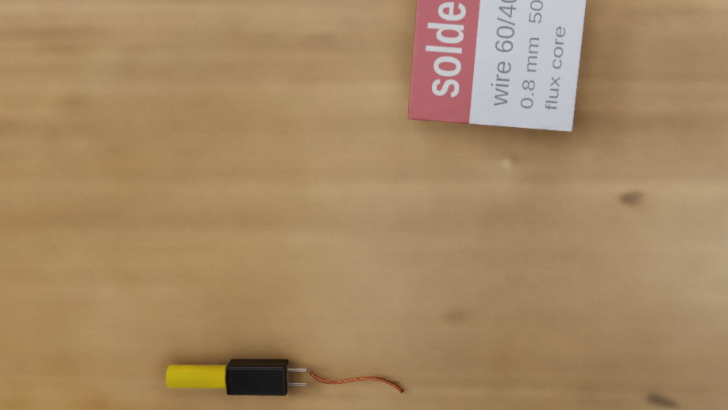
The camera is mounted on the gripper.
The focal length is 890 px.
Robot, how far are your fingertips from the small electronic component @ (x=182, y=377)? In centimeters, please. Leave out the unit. 17.1
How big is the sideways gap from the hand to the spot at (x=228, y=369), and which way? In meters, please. 0.026 left
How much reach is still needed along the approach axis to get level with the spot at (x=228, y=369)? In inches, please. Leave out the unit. 4.3
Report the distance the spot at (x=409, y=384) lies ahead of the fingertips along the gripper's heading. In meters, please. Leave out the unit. 0.110
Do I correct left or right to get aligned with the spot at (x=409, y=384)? right
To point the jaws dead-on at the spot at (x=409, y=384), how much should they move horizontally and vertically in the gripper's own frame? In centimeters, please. 2.2 right and 13.0 down
